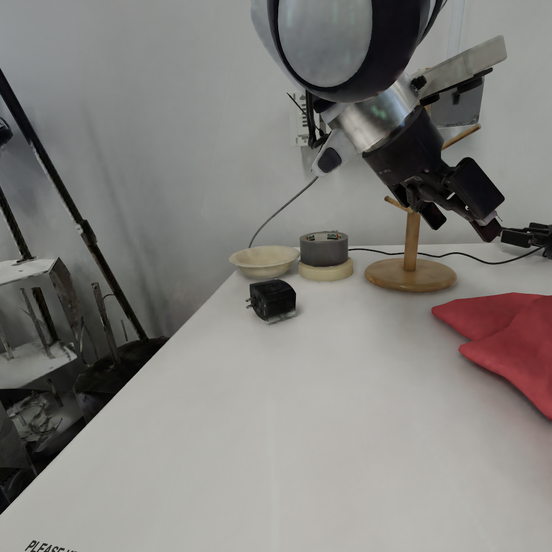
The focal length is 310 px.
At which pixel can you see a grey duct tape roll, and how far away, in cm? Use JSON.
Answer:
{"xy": [332, 254], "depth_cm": 61.2}

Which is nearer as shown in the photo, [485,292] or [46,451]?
[485,292]

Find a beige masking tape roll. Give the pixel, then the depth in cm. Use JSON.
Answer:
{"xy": [331, 276], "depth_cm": 60.4}

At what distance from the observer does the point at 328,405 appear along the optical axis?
0.307 metres

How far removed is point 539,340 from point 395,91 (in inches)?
10.90

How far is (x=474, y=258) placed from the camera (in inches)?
25.50

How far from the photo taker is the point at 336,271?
0.603 m

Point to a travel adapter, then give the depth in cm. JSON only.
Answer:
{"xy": [263, 299], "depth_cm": 45.4}

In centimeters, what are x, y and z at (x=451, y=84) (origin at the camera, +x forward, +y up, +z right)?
(29.6, 18.5, 16.9)

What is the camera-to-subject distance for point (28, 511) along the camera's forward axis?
232mm

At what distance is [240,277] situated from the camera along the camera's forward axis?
0.671 m

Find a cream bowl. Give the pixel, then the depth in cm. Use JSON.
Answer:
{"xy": [277, 264], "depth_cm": 61.8}

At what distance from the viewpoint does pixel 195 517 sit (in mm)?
218

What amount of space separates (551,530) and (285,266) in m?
0.515

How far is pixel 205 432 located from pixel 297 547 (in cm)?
12.4

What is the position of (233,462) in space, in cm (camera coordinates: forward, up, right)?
(25.6, -15.6, -3.6)

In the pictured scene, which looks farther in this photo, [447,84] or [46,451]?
[46,451]

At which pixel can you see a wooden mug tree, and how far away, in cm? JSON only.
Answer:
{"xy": [445, 277], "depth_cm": 54.7}

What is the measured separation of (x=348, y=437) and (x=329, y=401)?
1.77 inches

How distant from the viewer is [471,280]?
563mm

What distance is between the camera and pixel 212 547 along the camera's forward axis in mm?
200

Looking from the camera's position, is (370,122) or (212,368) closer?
(370,122)
